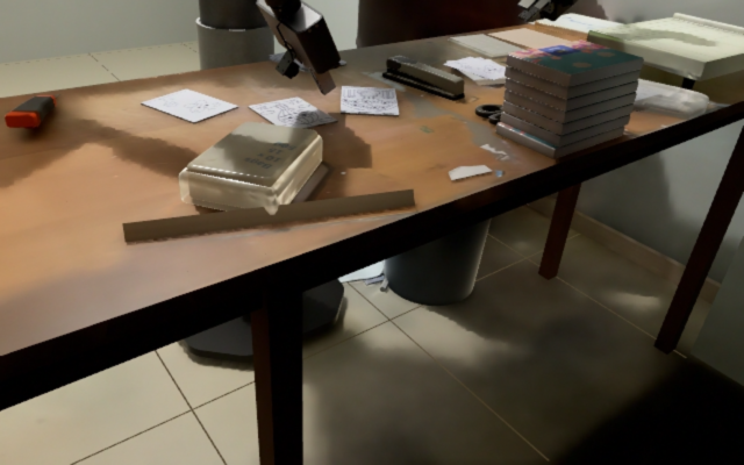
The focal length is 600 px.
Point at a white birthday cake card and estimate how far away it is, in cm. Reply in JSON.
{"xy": [374, 105], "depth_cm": 98.7}
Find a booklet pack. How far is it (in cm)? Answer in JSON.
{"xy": [552, 100], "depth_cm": 82.8}
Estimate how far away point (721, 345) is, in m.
1.69
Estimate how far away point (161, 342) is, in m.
0.61
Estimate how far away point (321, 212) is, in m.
0.68
